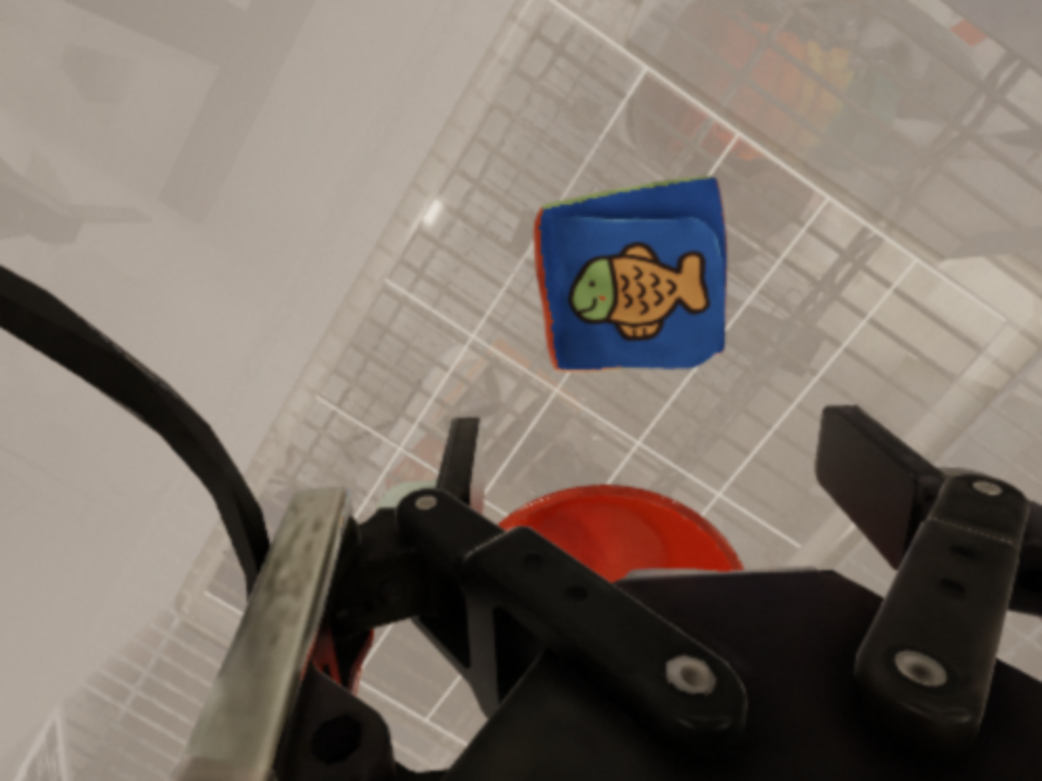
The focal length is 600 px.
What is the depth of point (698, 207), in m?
0.251
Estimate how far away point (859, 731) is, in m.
0.068
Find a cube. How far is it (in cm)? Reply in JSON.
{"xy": [625, 293], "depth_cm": 24.7}
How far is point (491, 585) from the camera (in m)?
0.089
